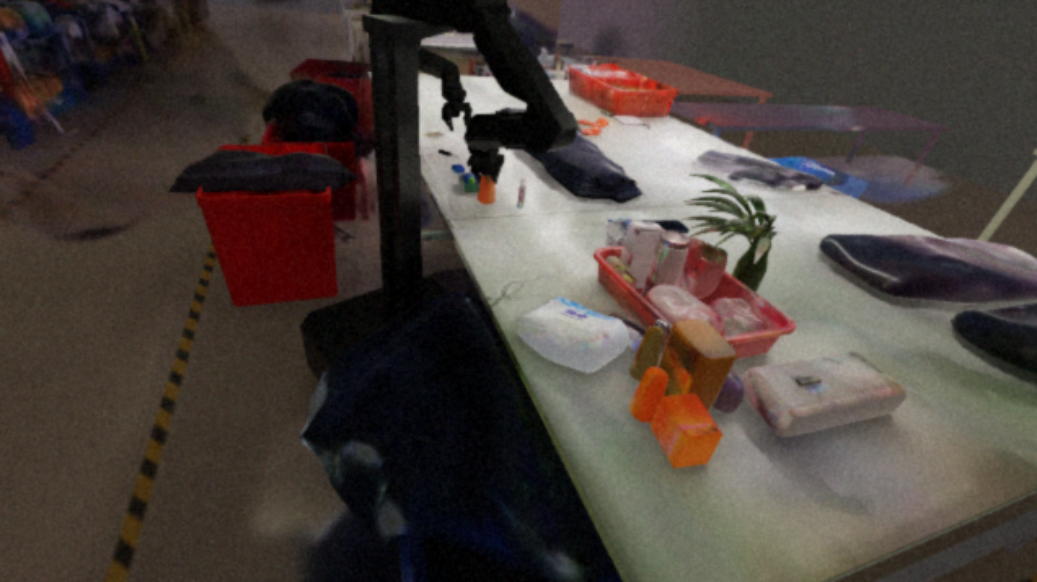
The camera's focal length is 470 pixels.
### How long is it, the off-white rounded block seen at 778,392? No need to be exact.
1 ft

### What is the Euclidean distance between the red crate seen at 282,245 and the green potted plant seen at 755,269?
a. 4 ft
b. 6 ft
b

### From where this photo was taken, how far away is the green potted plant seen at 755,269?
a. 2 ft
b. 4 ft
b

